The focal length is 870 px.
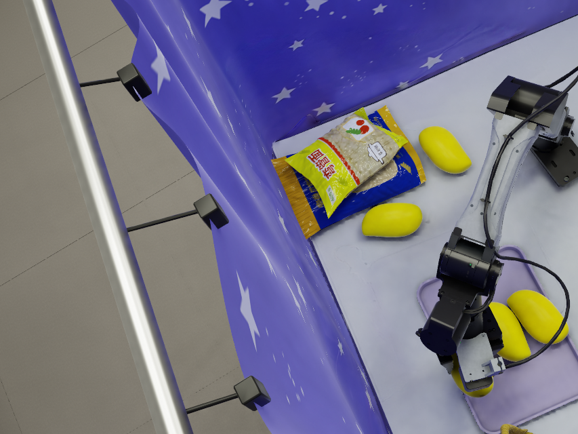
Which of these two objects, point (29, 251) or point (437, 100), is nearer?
point (437, 100)

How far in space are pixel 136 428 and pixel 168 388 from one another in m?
1.97

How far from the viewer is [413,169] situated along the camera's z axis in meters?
1.66

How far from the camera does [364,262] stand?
5.365 feet

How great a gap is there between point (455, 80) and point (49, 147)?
1503 mm

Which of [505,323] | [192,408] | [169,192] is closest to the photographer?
[192,408]

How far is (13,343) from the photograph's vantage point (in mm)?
2552

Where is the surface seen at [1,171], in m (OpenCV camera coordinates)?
(-0.909, -0.145, 2.773)

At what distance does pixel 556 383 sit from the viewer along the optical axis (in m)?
1.48

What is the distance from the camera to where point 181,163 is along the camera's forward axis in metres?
2.65

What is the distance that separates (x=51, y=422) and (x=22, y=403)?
11.0 centimetres

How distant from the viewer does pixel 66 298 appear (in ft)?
8.43

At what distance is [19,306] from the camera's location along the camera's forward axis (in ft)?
8.50

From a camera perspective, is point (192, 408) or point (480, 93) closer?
point (192, 408)

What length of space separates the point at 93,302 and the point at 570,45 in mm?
1519

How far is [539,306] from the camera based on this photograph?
148.1 centimetres

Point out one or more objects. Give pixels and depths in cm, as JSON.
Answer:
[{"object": "food bag", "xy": [353, 148], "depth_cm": 162.6}, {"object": "yellow mango", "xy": [526, 304], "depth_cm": 149.1}]

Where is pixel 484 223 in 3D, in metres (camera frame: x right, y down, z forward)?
(0.270, 0.009, 1.201)
